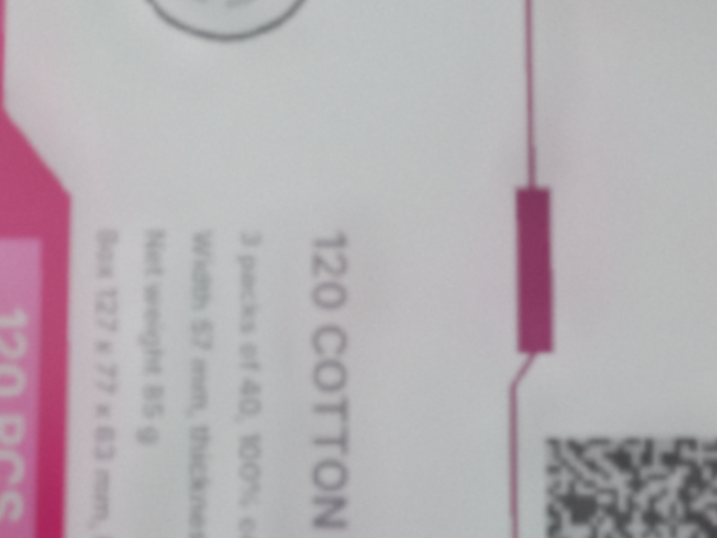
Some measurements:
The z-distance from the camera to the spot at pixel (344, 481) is nine centimetres.
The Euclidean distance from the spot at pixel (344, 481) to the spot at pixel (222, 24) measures four centimetres.
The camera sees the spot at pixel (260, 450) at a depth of nine centimetres.
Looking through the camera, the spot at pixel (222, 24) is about nine centimetres away.
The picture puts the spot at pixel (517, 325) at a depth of nine centimetres.
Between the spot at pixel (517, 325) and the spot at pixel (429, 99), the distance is two centimetres.
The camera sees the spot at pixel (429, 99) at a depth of nine centimetres.
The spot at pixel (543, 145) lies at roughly nine centimetres from the camera.
